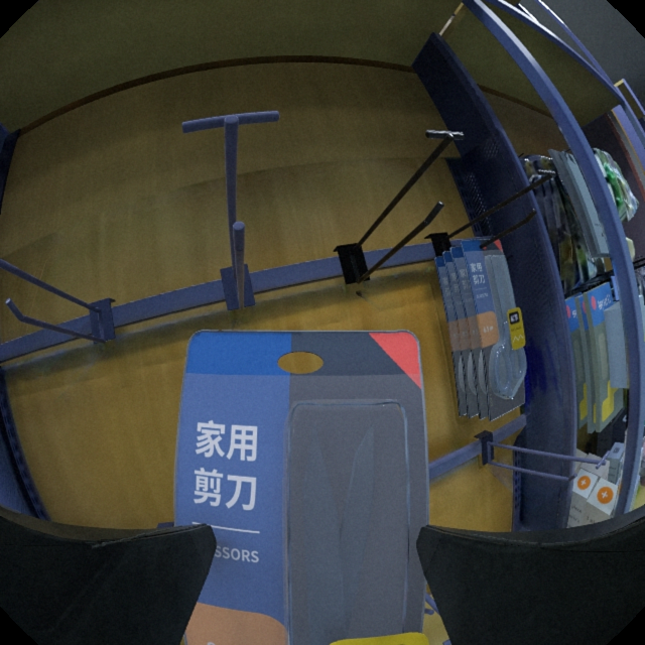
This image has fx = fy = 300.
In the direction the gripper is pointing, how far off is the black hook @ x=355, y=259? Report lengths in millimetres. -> 331 mm
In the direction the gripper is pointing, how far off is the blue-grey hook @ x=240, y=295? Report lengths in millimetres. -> 202 mm
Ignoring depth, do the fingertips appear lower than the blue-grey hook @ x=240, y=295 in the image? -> yes
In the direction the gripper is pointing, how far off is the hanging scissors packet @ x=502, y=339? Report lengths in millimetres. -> 267 mm
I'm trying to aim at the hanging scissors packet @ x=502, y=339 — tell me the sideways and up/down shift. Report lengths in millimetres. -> 241 mm to the right; 0 mm up
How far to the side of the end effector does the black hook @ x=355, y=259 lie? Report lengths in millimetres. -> 47 mm to the right
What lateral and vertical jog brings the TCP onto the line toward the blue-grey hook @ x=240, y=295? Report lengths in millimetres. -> 74 mm to the left; 59 mm up
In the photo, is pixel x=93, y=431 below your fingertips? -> no
